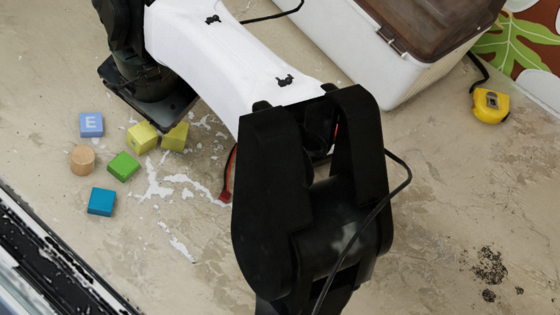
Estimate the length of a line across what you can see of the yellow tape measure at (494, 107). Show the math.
True size ≈ 6.0 cm
Edges: (472, 102), (510, 112)
Size in the image = √((510 − 472)² + (112 − 102)²) = 39 px
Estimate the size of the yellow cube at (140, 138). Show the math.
True size ≈ 4.0 cm
Edges: (130, 147), (153, 128)
Size in the image = √((153 − 130)² + (147 − 128)²) = 30 px
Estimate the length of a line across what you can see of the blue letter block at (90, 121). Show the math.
True size ≈ 3.3 cm
Edges: (90, 112), (91, 137)
Size in the image = √((91 − 90)² + (137 − 112)²) = 25 px
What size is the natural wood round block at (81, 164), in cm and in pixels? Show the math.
True size ≈ 4.0 cm
Edges: (81, 176), (83, 144)
Size in the image = √((83 − 81)² + (176 − 144)²) = 32 px
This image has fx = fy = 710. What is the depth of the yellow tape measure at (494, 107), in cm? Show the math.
Depth = focal length × true size ÷ size in the image = 710 × 6.0 ÷ 39 = 109.2 cm
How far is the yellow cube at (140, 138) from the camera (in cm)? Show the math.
Depth = focal length × true size ÷ size in the image = 710 × 4.0 ÷ 30 = 94.7 cm
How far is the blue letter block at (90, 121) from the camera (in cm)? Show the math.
Depth = focal length × true size ÷ size in the image = 710 × 3.3 ÷ 25 = 93.7 cm
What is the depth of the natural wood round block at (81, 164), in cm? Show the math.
Depth = focal length × true size ÷ size in the image = 710 × 4.0 ÷ 32 = 88.8 cm
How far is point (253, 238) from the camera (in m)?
0.459
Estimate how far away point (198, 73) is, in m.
0.528
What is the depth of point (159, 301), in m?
0.821
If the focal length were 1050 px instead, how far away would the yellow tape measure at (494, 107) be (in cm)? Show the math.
Depth = focal length × true size ÷ size in the image = 1050 × 6.0 ÷ 39 = 161.5 cm
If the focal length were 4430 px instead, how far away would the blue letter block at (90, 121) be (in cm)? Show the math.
Depth = focal length × true size ÷ size in the image = 4430 × 3.3 ÷ 25 = 584.8 cm
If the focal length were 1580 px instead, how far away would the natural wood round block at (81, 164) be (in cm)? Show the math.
Depth = focal length × true size ÷ size in the image = 1580 × 4.0 ÷ 32 = 197.5 cm
